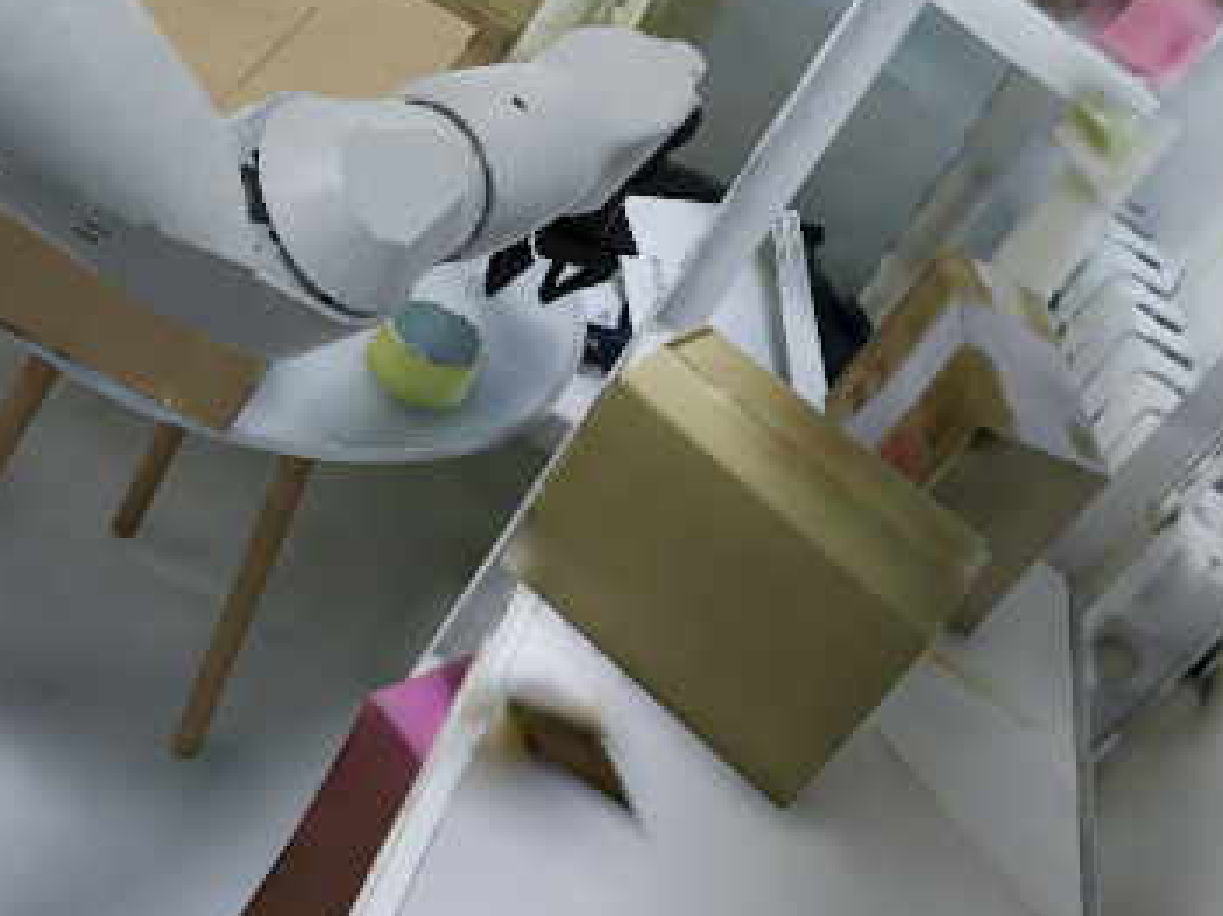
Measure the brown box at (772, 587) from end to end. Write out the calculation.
Real span ≈ 19.5 cm
Edges: (577, 431), (894, 685)
Span in the image = sqrt((894 - 577)^2 + (685 - 431)^2) = 406 px
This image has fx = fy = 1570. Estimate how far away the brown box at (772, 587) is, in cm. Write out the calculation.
Depth = focal length * real span / span in the image = 1570 * 19.5 / 406 = 75.4 cm
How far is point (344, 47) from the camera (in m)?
1.258
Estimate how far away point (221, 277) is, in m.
0.676
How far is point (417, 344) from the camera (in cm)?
131.4
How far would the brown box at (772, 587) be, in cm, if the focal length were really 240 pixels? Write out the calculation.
Depth = focal length * real span / span in the image = 240 * 19.5 / 406 = 11.5 cm
